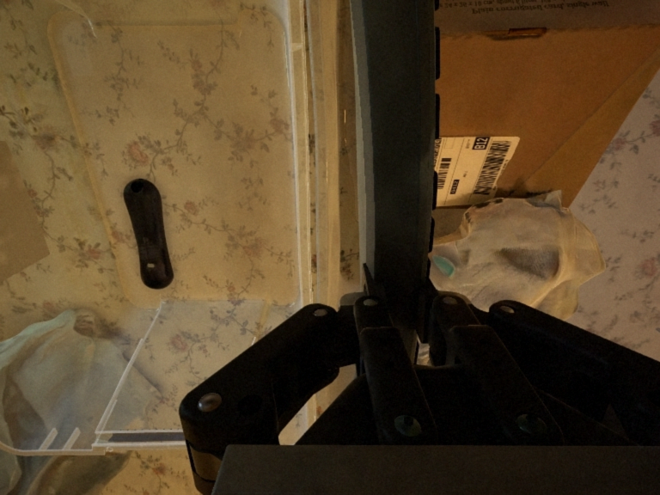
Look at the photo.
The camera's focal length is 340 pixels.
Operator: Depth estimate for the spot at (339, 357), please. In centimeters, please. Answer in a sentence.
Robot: In camera coordinates, the spot at (339, 357) has a depth of 12.0 cm.
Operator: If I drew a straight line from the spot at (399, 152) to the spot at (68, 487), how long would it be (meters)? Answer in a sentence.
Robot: As the crow flies, the spot at (399, 152) to the spot at (68, 487) is 0.660 m.
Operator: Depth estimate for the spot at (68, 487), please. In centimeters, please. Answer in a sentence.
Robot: Looking through the camera, the spot at (68, 487) is about 48.9 cm away.
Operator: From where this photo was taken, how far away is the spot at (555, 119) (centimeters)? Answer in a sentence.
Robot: The spot at (555, 119) sits 36.2 cm from the camera.
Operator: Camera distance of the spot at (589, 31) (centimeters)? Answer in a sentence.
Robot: The spot at (589, 31) is at a depth of 30.1 cm.
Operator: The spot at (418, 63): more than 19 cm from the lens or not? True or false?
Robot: False
